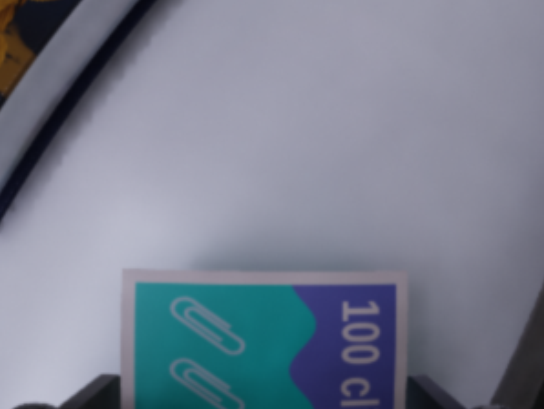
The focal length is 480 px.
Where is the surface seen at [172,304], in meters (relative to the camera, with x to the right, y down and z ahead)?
(-0.024, 0.024, 0.112)

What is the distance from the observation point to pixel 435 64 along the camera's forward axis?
0.604 feet

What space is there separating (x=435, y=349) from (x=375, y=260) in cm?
4.1

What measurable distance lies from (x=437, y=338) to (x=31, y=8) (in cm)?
18.6

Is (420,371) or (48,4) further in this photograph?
(420,371)

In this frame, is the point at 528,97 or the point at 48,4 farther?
the point at 528,97

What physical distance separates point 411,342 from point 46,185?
5.95 inches

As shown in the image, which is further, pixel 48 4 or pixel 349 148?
pixel 349 148

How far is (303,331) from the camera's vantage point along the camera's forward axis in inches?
4.38

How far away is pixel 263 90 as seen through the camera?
0.182 meters

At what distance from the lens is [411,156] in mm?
178

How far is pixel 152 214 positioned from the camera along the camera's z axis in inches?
6.85

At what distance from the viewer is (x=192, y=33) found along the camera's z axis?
0.186 m

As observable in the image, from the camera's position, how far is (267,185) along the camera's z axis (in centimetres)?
17.6

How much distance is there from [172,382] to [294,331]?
0.032m

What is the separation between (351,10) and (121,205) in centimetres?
12.1

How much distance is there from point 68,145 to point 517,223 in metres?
0.179

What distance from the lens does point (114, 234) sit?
0.173 metres

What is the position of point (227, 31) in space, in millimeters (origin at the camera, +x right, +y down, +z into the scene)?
(-18, -70, 186)

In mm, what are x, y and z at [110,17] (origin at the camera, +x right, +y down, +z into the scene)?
(-65, -76, 178)

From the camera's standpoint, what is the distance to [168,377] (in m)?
0.110
